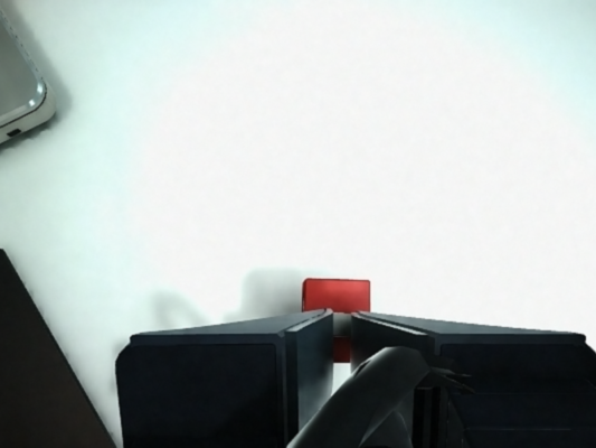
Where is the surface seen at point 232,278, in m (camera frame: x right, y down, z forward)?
(-0.028, 0.023, 0.189)

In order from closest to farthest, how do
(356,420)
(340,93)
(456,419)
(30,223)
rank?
(356,420)
(456,419)
(30,223)
(340,93)

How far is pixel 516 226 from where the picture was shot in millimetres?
205

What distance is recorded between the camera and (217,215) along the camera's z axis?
0.633 feet

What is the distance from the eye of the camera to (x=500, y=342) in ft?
0.228

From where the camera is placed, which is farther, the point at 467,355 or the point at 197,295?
the point at 197,295

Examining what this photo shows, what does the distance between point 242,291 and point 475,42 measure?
17.4 cm

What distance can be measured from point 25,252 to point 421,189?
0.173 m

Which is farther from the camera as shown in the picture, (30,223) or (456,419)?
(30,223)

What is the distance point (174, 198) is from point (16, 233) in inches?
2.51

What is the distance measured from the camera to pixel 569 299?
20.2cm

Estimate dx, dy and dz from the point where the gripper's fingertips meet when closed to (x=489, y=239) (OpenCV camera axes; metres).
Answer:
(0.077, -0.026, 0.055)

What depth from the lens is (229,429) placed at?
0.074 metres

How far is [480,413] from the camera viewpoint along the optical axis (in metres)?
0.061

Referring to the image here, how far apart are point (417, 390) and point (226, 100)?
0.534ft

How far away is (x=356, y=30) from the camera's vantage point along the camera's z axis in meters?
0.216

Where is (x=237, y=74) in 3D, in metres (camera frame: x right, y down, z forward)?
(-0.028, -0.070, 0.205)

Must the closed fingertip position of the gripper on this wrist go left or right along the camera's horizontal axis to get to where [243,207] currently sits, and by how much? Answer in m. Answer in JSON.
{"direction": "left", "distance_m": 0.039}

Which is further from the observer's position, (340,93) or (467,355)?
(340,93)

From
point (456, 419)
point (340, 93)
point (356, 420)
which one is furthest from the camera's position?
point (340, 93)

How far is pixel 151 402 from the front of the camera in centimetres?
7.4

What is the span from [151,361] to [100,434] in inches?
4.90

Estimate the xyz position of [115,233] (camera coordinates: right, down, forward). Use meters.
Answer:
(-0.077, 0.004, 0.187)

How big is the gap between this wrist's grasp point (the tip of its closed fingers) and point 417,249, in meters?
0.069

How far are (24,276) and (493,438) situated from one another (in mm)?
185

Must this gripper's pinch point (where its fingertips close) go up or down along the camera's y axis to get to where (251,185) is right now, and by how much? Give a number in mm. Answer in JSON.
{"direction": "up", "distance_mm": 51}

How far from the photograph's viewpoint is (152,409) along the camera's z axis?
7.4 cm
